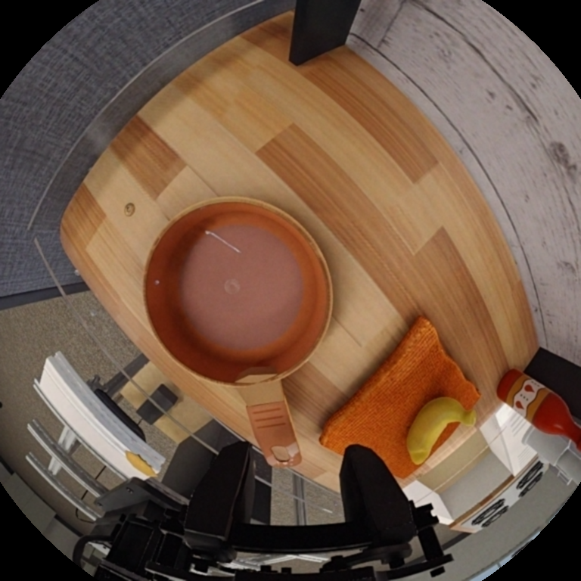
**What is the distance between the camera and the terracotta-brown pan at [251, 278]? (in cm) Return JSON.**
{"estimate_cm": 12.5}

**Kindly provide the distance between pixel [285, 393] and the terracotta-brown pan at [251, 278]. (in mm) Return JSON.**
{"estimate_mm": 75}

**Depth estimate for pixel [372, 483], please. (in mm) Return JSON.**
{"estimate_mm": 63}

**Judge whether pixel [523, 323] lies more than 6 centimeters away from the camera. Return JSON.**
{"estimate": true}

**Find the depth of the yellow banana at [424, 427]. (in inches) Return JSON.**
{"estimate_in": 4.8}

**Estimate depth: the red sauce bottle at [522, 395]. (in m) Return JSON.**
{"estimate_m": 0.117}

